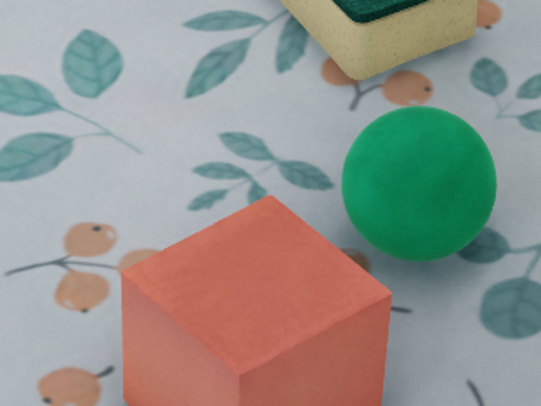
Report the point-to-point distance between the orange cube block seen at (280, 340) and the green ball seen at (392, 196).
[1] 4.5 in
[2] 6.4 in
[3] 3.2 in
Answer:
[1] 4.5 in
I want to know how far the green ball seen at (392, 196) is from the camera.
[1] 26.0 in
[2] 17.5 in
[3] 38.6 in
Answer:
[3] 38.6 in
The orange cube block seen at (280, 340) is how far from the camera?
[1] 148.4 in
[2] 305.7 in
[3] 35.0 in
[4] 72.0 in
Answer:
[3] 35.0 in
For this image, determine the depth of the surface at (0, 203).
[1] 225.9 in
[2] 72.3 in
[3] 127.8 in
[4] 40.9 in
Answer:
[4] 40.9 in
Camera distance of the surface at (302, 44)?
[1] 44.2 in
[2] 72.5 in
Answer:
[1] 44.2 in
